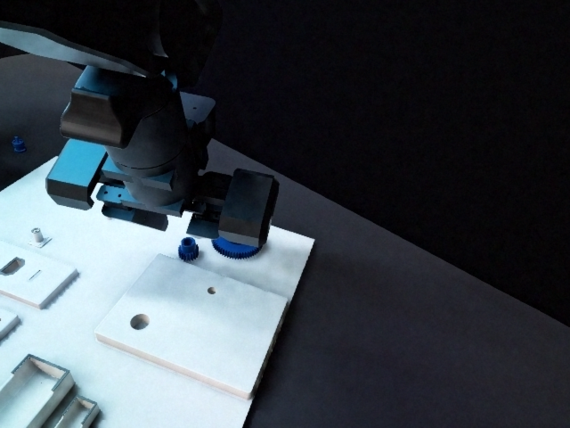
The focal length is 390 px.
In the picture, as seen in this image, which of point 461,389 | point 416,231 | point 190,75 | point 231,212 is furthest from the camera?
point 416,231

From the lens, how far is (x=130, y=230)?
18.11 inches

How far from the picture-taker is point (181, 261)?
1.368 ft

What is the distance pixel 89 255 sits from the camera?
16.67 inches

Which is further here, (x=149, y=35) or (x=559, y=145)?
(x=559, y=145)

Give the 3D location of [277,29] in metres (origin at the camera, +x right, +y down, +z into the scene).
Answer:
(-0.017, -0.415, 0.877)

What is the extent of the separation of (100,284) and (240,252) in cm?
14.8

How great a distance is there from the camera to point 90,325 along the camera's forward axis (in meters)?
0.361

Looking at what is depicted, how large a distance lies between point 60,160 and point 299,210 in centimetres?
30.5

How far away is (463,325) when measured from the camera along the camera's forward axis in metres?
0.429

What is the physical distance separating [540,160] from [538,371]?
0.460 metres

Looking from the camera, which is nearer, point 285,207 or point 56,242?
point 56,242

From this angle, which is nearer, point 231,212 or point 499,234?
point 231,212

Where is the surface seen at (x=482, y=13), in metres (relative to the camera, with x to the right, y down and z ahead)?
(0.332, -0.337, 0.654)

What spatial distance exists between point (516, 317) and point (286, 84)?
702 mm

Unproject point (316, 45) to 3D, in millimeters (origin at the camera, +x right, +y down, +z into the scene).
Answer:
(69, -368, 847)

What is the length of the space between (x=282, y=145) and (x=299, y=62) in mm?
218

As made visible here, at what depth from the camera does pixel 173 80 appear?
0.234 meters

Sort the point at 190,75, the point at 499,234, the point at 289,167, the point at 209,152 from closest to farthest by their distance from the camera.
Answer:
the point at 190,75 → the point at 209,152 → the point at 499,234 → the point at 289,167

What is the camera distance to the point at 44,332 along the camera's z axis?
350 mm

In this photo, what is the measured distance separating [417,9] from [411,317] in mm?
568

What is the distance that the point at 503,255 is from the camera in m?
0.833

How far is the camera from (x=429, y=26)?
708 millimetres
